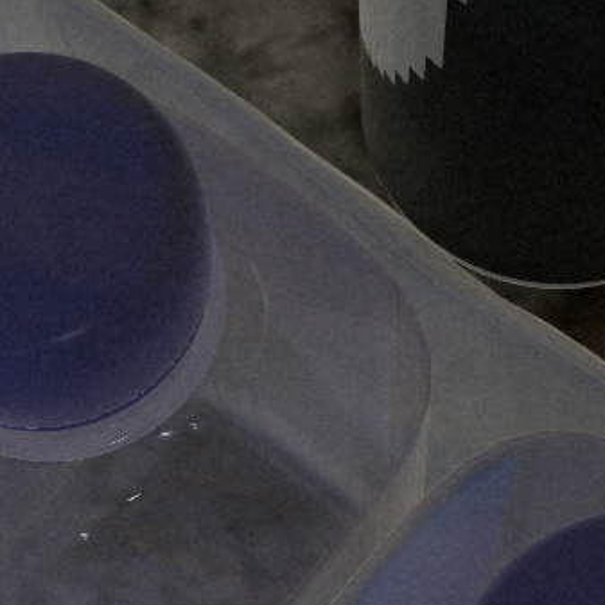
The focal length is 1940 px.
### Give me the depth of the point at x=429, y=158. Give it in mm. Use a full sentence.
The z-distance from the camera to the point at x=429, y=158 is 310 mm.

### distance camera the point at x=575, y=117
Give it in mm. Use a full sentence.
Looking through the camera, the point at x=575, y=117 is about 275 mm away.

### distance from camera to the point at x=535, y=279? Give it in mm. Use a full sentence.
The distance from the camera to the point at x=535, y=279 comes out to 335 mm.

